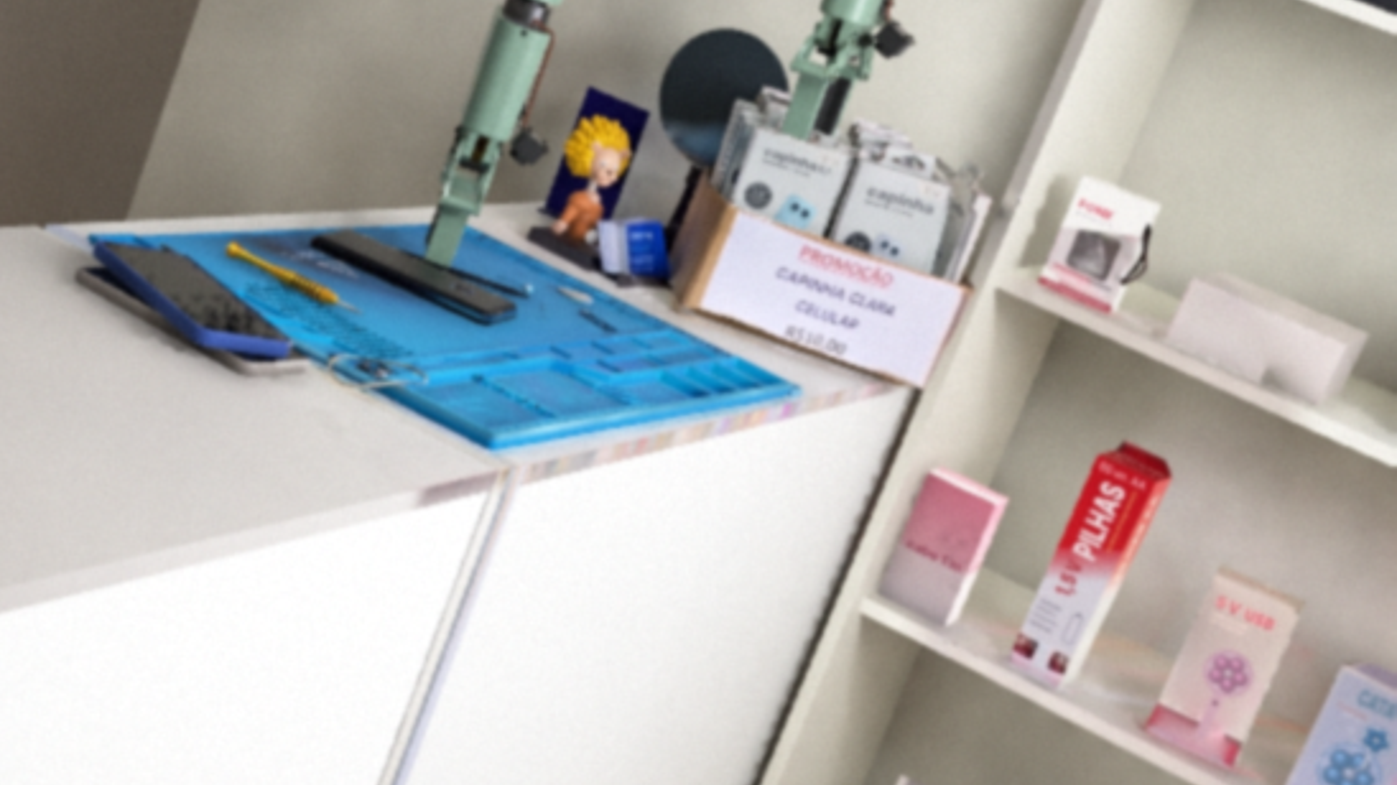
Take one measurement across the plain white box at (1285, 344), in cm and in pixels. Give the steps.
Real size ≈ 17.1 cm
Endpoints: (1183, 299), (1350, 373)
Apparent size = √((1350 - 1183)² + (373 - 299)²) = 183 px
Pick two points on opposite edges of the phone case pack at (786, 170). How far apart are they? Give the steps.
Real size ≈ 8.5 cm
Endpoints: (744, 155), (836, 189)
Apparent size = √((836 - 744)² + (189 - 155)²) = 98 px
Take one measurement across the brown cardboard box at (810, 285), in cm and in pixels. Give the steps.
Real size ≈ 26.3 cm
Endpoints: (678, 230), (947, 342)
Apparent size = √((947 - 678)² + (342 - 230)²) = 291 px
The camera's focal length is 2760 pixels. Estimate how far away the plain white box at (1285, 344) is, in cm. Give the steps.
Distance = focal length × real size / apparent size = 2760 × 17.1 / 183 = 257.9 cm
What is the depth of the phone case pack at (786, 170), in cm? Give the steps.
Distance = focal length × real size / apparent size = 2760 × 8.5 / 98 = 239.4 cm
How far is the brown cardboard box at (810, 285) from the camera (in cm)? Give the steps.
Distance = focal length × real size / apparent size = 2760 × 26.3 / 291 = 249.4 cm
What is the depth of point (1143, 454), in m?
2.545
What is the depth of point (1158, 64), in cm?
273.3
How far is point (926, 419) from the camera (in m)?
2.548
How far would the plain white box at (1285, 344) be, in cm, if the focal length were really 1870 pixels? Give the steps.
Distance = focal length × real size / apparent size = 1870 × 17.1 / 183 = 174.7 cm
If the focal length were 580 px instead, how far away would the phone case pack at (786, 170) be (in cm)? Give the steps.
Distance = focal length × real size / apparent size = 580 × 8.5 / 98 = 50.3 cm
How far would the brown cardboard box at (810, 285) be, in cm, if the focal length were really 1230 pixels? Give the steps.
Distance = focal length × real size / apparent size = 1230 × 26.3 / 291 = 111.2 cm
